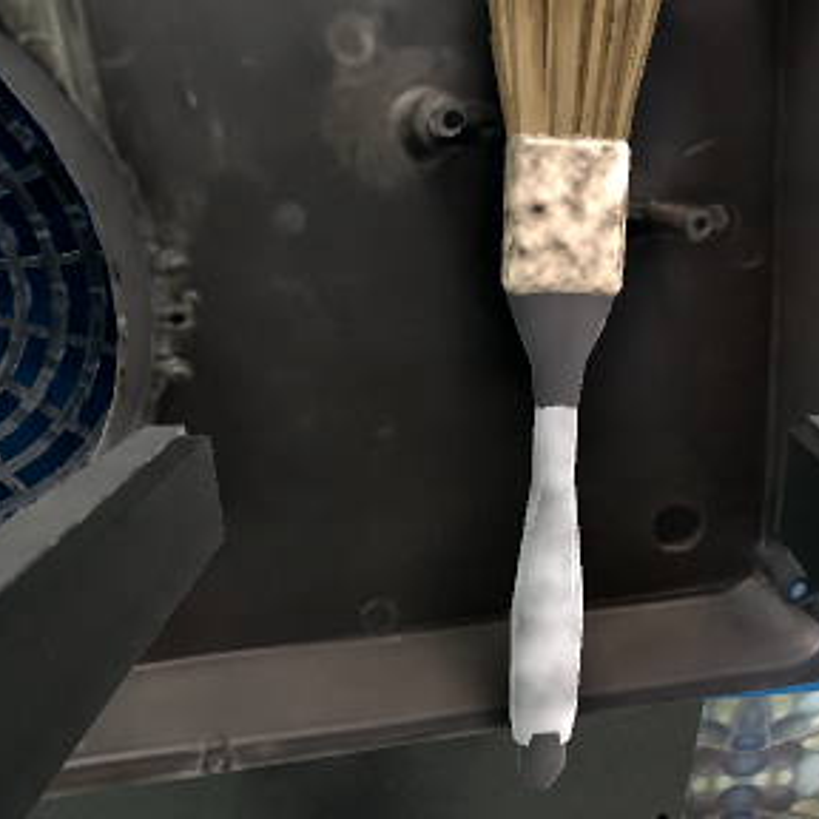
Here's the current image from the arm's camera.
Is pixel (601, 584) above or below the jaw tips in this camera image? Below.
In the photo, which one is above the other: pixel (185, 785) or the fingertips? The fingertips.
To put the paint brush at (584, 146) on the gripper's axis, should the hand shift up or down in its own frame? Up.
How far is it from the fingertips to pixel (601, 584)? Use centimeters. 11.7 centimeters.
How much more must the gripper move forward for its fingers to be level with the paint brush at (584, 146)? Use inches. 3.0 inches.
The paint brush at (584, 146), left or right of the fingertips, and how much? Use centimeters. Right 1.7 centimeters.
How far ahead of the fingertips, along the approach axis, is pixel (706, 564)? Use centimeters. 9.4 centimeters.
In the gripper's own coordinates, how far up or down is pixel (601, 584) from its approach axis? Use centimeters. Down 6.9 centimeters.
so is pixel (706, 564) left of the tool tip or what No.
